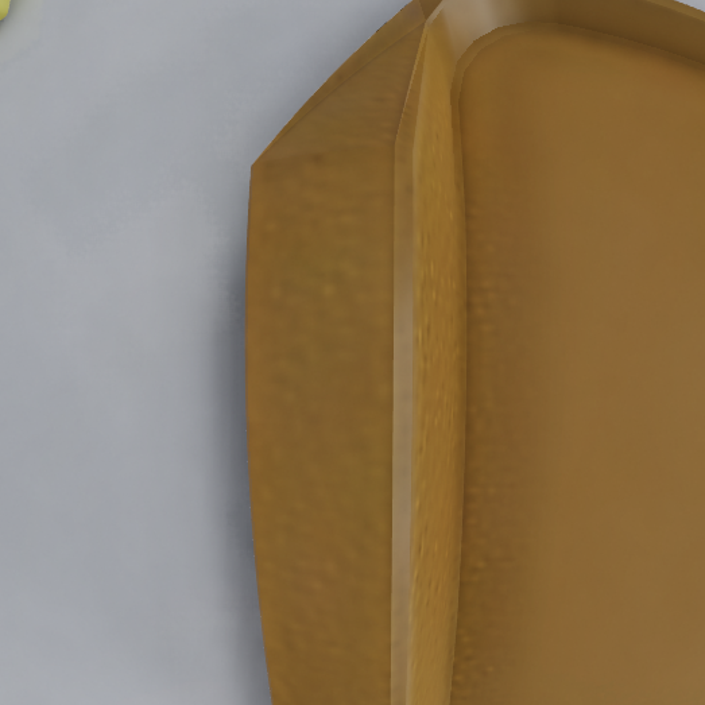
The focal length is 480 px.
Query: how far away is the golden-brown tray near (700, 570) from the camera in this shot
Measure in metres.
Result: Maybe 0.088 metres.
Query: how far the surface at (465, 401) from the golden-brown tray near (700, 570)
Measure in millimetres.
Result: Around 75 millimetres, point to point.
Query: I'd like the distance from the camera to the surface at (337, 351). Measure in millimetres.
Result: It's about 66 millimetres away.
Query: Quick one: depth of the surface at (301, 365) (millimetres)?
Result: Looks like 67 millimetres.
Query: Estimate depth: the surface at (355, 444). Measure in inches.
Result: That's 2.5 inches.
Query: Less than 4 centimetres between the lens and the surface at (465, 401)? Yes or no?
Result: no
